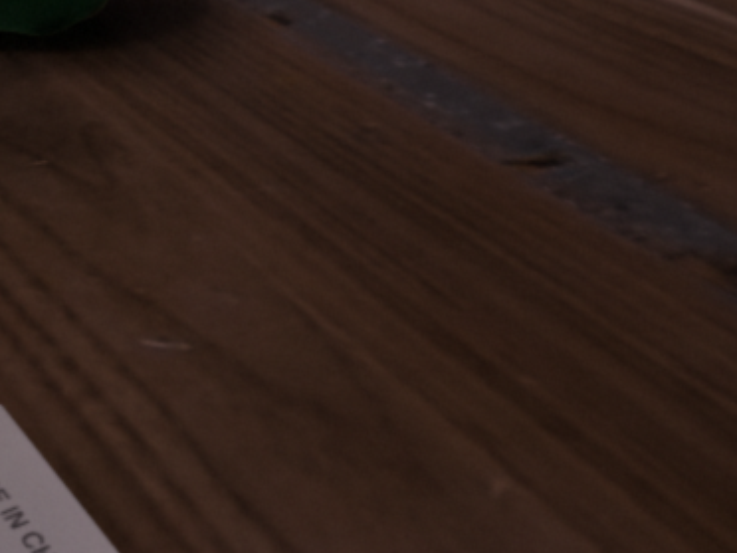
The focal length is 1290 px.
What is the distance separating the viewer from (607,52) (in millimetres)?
346

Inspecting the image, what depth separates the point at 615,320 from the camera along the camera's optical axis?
0.231 m

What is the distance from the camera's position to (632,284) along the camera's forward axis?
242mm

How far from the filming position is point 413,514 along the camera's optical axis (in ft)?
0.607

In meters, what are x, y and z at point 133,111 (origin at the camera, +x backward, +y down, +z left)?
(-0.313, -0.039, 0.056)

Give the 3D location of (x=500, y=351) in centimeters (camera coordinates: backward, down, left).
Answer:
(-22.2, 1.3, -2.3)

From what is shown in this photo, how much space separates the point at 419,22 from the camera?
0.366 metres

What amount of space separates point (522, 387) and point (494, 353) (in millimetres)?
11

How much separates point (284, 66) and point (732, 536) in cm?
19.5

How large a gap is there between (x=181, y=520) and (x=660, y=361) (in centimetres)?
8.7

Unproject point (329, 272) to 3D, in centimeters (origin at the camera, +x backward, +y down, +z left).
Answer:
(-24.6, -0.1, 0.7)

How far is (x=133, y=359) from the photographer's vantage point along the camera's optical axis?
0.721 feet

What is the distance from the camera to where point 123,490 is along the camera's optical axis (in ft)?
0.620

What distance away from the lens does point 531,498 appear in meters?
0.188

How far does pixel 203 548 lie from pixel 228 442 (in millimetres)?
24

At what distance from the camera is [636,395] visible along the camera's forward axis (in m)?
0.211
